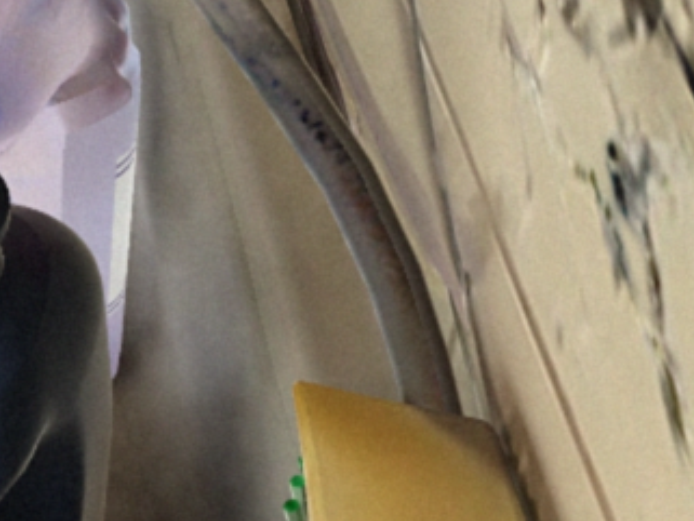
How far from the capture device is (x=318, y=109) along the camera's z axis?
0.438m

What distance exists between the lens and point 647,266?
311 mm

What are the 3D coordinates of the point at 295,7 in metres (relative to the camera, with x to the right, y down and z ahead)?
(-0.022, -0.103, 0.618)

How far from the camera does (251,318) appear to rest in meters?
0.516

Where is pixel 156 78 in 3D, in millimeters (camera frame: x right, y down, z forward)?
(-80, -76, 627)

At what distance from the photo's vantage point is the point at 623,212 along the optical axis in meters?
0.319

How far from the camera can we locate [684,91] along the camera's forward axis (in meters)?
0.284

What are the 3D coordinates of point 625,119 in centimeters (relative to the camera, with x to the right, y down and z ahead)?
(5.6, -2.8, 31.2)

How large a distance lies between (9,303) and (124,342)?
0.329 m

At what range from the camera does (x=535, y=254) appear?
37.7cm

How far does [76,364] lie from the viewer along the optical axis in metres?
0.476

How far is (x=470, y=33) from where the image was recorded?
40.1cm

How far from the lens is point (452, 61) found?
1.377 ft
